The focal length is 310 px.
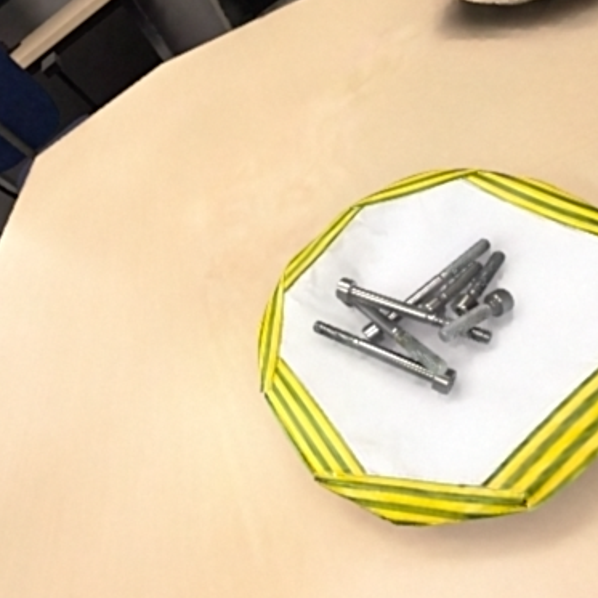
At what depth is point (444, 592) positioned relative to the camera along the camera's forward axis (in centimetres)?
8.0

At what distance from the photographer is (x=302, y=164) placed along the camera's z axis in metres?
0.264

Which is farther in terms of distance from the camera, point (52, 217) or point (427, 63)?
point (52, 217)

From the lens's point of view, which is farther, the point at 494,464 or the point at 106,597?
the point at 106,597

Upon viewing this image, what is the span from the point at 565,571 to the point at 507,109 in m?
0.230

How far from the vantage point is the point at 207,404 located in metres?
0.178

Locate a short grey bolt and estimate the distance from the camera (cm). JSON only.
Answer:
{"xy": [454, 329], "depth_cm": 10.4}

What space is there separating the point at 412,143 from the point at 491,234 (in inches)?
4.30

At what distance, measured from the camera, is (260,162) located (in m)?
0.297

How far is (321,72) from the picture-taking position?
334mm

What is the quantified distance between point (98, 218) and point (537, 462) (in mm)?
446

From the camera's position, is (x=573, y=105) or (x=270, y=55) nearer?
(x=573, y=105)

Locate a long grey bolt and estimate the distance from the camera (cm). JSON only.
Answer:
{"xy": [351, 292], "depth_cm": 13.5}

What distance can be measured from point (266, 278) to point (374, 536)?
155mm

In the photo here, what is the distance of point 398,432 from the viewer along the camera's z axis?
0.103 m

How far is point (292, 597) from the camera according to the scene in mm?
103

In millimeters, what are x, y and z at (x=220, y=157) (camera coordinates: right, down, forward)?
(-63, -123, 340)

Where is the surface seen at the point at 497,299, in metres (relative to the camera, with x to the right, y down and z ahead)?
(0.075, 0.001, 0.106)

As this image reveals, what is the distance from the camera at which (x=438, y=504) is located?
0.075 metres
